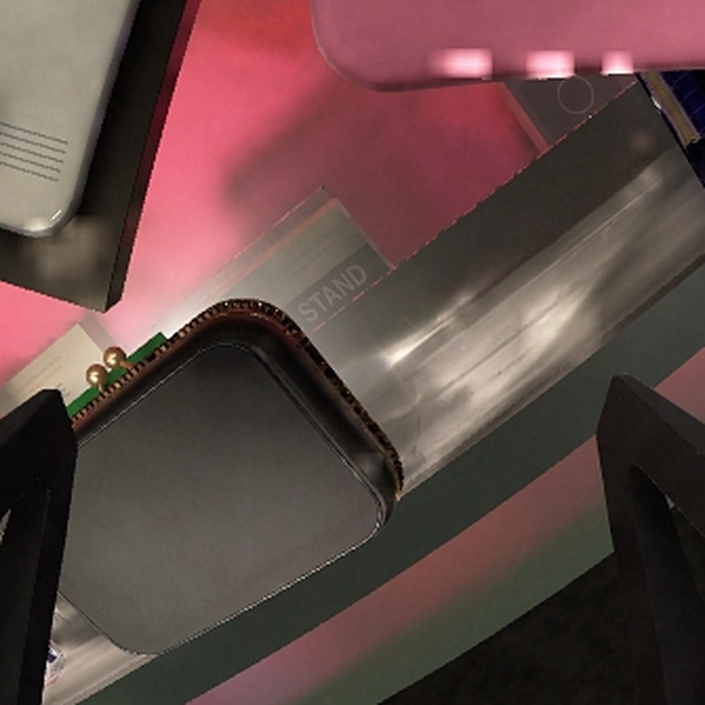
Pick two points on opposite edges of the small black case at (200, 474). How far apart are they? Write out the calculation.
Real size ≈ 7.8 cm
Edges: (138, 362), (269, 598)
Size in the image = √((269 − 138)² + (598 − 362)²) = 270 px
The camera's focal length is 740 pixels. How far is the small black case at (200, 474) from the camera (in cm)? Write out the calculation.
Depth = focal length × real size / size in the image = 740 × 7.8 / 270 = 21.4 cm
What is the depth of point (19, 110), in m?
0.182
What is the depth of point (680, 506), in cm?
8.7
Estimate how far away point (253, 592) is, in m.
0.203
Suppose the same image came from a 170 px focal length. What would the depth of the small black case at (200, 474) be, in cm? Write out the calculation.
Depth = focal length × real size / size in the image = 170 × 7.8 / 270 = 4.9 cm
